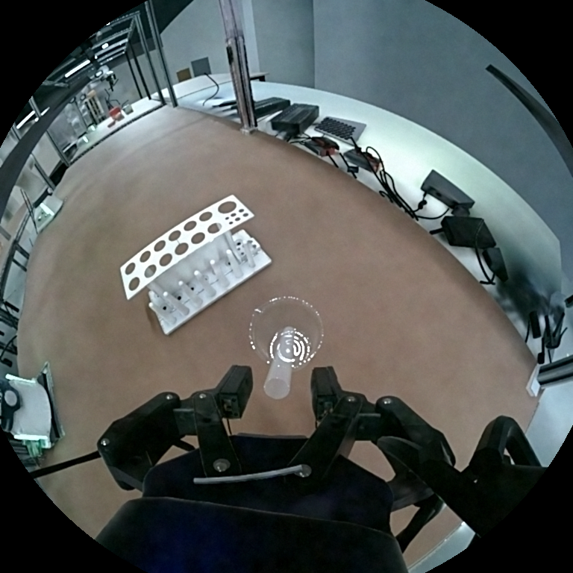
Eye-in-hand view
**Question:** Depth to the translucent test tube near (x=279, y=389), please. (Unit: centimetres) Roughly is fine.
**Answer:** 15

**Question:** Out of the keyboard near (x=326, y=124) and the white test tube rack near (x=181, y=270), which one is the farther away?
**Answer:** keyboard

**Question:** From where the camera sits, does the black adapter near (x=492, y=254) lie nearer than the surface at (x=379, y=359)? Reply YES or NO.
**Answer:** NO.

